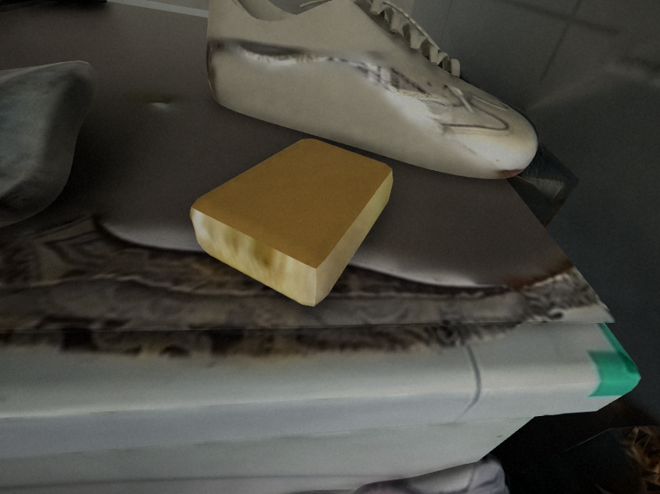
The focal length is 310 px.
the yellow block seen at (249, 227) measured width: 6 cm
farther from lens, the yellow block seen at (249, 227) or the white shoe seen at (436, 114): the white shoe
